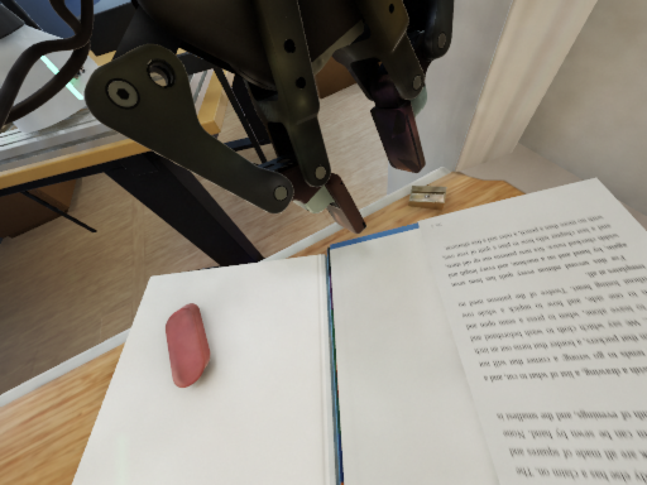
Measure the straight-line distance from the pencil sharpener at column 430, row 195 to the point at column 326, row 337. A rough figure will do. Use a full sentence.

The actual distance between the pencil sharpener at column 430, row 195 and the point at column 326, row 337 is close to 16 cm.

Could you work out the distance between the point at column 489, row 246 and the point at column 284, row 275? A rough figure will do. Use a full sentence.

The 3D distance between the point at column 489, row 246 and the point at column 284, row 275 comes to 13 cm.

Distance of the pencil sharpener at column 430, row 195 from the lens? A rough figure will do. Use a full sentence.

Judging by eye, the pencil sharpener at column 430, row 195 is 22 cm from the camera.

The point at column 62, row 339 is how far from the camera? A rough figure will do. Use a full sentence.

Measured from the camera, the point at column 62, row 339 is 110 cm away.

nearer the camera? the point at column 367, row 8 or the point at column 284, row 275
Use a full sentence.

Between the point at column 367, row 8 and the point at column 284, row 275, the lens is nearest to the point at column 367, row 8.

